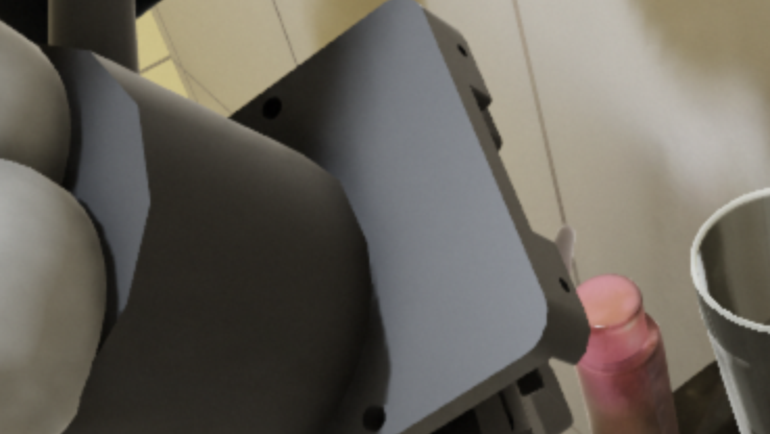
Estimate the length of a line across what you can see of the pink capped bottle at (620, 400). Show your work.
Actual span ≈ 3.1 cm
Opposite edges: (586, 409), (671, 389)
Span in the image = √((671 - 586)² + (409 - 389)²) = 87 px
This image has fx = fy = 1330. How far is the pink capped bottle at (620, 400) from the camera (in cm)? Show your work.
Depth = focal length · actual span / span in the image = 1330 · 3.1 / 87 = 47.4 cm
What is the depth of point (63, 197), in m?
0.158
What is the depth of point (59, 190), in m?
0.159
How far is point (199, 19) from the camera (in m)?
1.203
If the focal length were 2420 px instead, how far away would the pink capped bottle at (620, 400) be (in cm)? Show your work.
Depth = focal length · actual span / span in the image = 2420 · 3.1 / 87 = 86.2 cm
